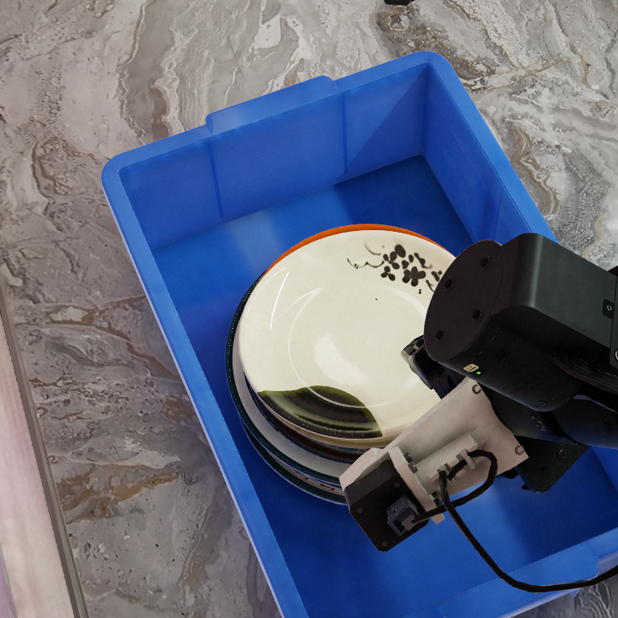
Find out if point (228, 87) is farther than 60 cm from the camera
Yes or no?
yes

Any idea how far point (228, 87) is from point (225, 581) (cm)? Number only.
38.6

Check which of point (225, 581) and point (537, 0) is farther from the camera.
point (537, 0)

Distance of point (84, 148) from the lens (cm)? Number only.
101.8

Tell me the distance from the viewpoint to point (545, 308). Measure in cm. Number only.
56.5

